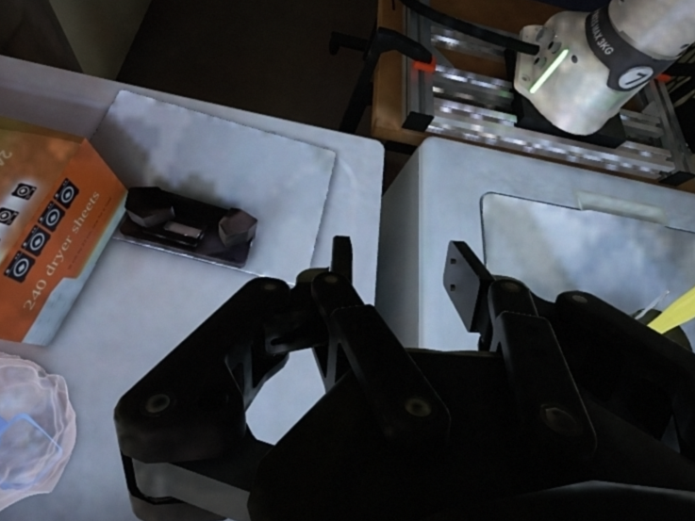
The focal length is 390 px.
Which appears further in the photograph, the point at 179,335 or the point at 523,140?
the point at 523,140

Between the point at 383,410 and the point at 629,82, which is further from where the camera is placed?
the point at 629,82

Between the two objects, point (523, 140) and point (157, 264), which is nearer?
point (157, 264)

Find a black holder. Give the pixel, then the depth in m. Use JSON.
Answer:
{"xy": [179, 235], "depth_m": 0.424}

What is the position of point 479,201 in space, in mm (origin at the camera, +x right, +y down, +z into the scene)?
(192, -90, 576)

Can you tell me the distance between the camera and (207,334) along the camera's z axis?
9.5 centimetres

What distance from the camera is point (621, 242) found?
61.0 centimetres

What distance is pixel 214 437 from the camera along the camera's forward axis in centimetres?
7.4

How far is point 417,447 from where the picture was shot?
0.229 ft

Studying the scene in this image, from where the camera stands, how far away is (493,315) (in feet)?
0.380

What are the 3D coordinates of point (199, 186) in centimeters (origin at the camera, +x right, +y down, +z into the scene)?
(-18.3, -9.3, 46.9)

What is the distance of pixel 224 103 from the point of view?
62.09 inches

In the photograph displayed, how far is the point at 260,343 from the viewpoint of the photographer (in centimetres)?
12.0

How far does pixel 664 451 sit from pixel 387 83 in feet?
2.080

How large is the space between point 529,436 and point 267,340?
7.2 centimetres

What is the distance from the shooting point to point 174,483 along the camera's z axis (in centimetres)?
7.7

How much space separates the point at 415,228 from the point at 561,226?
0.221m

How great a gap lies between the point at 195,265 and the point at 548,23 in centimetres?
66.0
